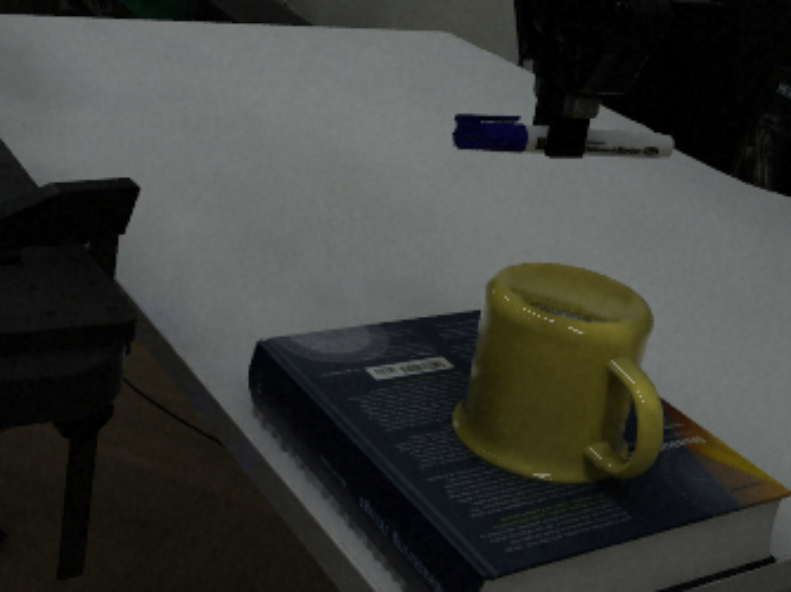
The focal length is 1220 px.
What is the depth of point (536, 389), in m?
0.609
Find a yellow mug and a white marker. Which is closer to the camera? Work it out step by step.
Yellow mug: pixel (517, 408), depth ≈ 61.7 cm
White marker: pixel (664, 148), depth ≈ 68.4 cm
Comparison: 61.7 < 68.4
Closer to the camera: yellow mug
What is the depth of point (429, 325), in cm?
77.1
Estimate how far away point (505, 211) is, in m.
1.143
